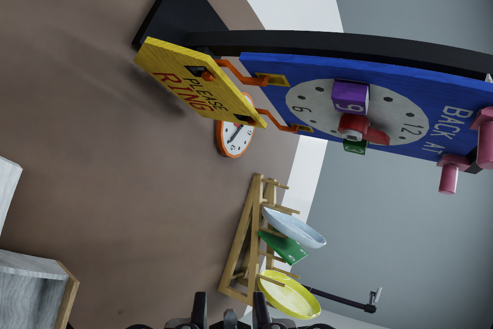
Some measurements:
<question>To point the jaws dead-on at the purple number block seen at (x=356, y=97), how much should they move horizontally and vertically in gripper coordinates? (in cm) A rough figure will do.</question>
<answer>8 to the right / 13 up</answer>
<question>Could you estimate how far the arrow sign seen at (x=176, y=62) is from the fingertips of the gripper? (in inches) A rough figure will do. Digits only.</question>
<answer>8</answer>
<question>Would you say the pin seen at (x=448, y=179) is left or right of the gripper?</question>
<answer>right</answer>
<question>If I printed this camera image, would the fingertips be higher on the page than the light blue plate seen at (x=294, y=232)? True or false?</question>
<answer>false</answer>
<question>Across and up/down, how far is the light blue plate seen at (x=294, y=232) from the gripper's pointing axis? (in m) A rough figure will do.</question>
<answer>0.14 to the right / 0.07 down</answer>
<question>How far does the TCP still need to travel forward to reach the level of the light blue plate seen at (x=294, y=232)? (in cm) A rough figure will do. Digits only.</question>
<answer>41</answer>
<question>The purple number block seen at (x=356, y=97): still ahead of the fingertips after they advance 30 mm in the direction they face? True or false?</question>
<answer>false</answer>
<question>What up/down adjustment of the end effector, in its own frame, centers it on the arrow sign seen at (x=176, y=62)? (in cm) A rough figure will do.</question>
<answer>18 up</answer>
